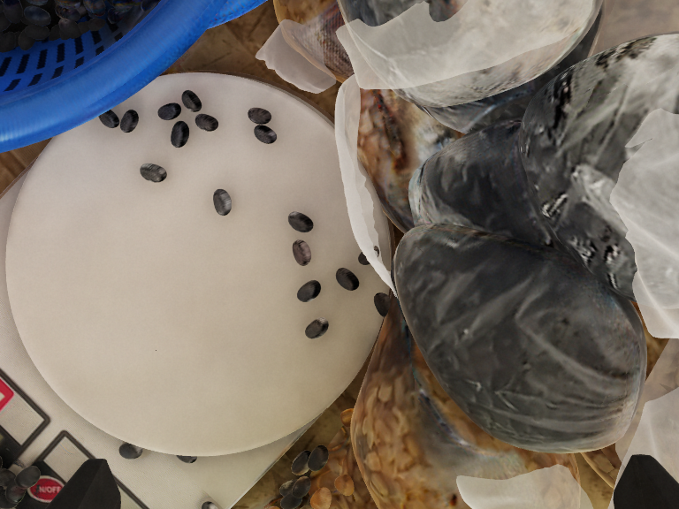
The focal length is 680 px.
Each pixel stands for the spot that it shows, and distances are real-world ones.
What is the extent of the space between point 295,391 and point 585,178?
5.45 inches

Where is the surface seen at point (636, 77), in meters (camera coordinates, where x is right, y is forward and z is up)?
(0.079, 0.182, 0.047)

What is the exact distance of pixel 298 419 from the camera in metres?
0.269

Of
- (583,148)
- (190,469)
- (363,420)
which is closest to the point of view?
(583,148)

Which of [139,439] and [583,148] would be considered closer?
[583,148]

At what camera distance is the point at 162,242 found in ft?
0.879

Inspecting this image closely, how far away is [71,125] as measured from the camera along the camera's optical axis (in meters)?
0.209

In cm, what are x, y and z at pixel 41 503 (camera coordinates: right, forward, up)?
(-12.6, 28.9, -10.5)

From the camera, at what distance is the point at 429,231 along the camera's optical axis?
241 millimetres

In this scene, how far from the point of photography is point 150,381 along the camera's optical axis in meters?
0.269

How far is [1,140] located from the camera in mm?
206

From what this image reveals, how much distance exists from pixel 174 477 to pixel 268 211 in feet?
0.381

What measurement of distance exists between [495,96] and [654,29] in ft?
0.179

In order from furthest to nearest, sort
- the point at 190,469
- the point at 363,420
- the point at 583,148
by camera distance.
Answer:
the point at 190,469 > the point at 363,420 > the point at 583,148

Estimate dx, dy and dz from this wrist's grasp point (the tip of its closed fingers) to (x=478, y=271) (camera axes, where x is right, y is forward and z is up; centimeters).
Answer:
(4.0, 10.0, 3.3)

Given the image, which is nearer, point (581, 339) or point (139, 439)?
point (581, 339)

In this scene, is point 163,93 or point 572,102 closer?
point 572,102

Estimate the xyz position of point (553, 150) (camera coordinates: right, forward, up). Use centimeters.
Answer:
(6.2, 19.8, 3.0)

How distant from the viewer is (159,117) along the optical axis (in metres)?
0.264

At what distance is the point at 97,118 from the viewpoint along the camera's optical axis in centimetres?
26.6

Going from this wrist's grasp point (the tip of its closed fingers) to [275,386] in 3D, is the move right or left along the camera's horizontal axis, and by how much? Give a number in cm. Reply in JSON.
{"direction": "left", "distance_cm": 3.0}

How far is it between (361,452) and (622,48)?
0.166 m

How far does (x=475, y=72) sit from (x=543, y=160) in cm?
3.7

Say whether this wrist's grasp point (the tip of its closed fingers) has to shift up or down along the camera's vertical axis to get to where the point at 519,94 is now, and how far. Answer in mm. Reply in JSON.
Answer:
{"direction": "up", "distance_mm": 91}

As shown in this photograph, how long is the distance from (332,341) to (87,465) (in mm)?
159

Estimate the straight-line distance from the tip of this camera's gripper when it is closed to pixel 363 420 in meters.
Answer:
0.140

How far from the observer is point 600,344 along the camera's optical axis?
8.22 inches
